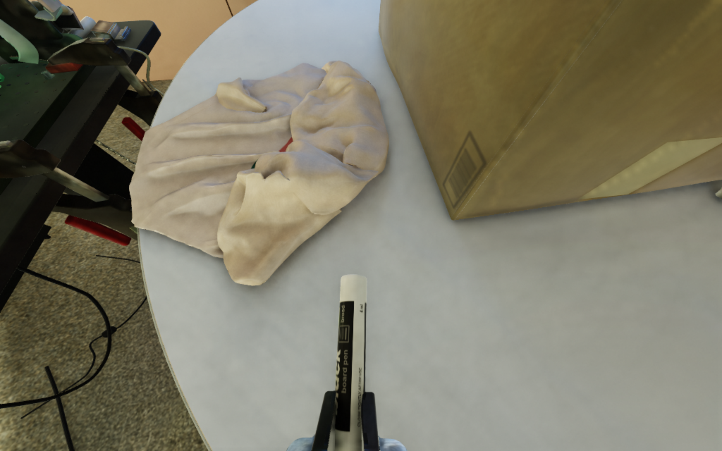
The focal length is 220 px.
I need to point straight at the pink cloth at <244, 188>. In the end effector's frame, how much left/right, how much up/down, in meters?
You'd move 0.117 meters left and 0.145 meters up.
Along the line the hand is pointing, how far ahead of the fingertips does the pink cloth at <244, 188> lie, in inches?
4.1 inches or so.
